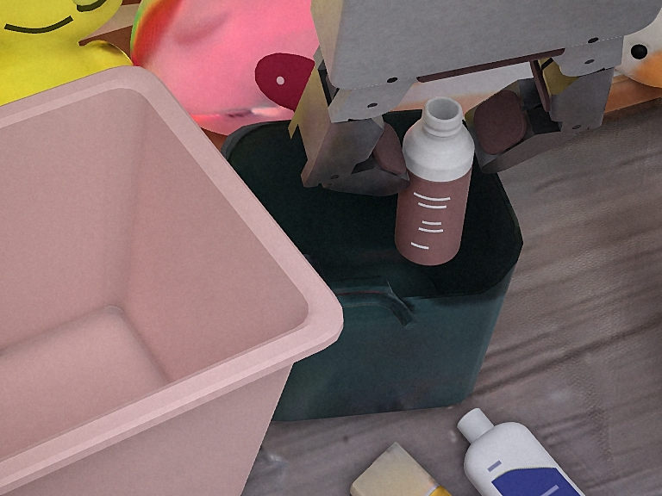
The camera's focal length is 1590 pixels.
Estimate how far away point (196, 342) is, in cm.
92.7
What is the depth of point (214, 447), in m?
0.847
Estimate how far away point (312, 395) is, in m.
0.951
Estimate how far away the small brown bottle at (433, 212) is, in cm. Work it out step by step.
Real size ≈ 3.8 cm
Opposite edges: (397, 207), (464, 217)
Apparent size = √((464 − 397)² + (217 − 207)²) = 68 px
Depth = focal length × real size ÷ apparent size = 1590 × 3.8 ÷ 68 = 88.9 cm
